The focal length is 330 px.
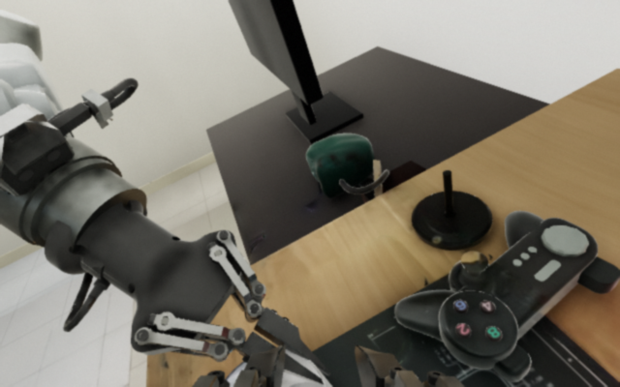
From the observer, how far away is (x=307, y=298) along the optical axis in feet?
1.14

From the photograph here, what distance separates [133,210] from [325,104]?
2.219ft

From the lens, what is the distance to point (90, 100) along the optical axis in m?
0.22

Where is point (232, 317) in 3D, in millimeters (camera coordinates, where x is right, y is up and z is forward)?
(-85, -137, 359)

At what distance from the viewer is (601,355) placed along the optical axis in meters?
0.23

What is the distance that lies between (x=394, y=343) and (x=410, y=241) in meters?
0.11

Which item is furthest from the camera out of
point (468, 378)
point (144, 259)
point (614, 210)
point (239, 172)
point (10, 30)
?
point (239, 172)

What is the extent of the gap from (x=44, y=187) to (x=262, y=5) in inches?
16.78

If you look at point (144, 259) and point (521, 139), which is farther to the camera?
point (521, 139)

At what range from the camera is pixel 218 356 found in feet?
0.66

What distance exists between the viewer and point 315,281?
1.181ft

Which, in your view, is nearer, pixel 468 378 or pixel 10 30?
pixel 468 378

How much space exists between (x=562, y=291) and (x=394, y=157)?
39.9 cm

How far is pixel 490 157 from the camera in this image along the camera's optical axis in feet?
1.36

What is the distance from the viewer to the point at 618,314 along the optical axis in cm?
25.0

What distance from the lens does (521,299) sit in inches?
9.34

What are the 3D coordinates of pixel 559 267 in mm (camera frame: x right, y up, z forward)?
(188, -56, 246)
